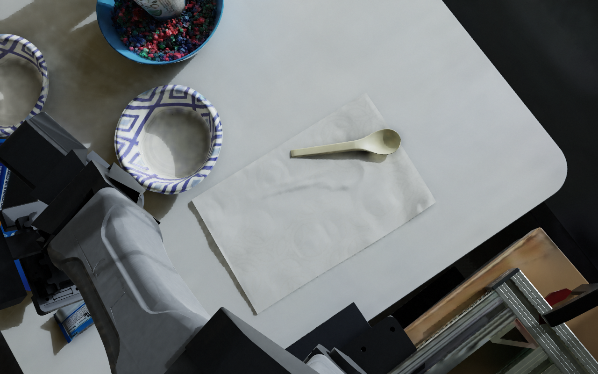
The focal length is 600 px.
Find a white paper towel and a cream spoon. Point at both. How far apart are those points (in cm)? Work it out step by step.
White paper towel: pixel (252, 221), depth: about 81.8 cm
Cream spoon: pixel (388, 143), depth: about 81.8 cm
Offset in the image plane: about 21.3 cm
Depth offset = 81.8 - 81.8 = 0.0 cm
Straight-line distance = sqrt(offset in the image plane^2 + depth offset^2) = sqrt(21.3^2 + 0.0^2) = 21.3 cm
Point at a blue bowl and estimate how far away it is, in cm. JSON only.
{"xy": [104, 25], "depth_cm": 82.1}
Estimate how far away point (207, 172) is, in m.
0.801
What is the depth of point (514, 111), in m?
0.815
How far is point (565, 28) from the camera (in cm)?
108.7
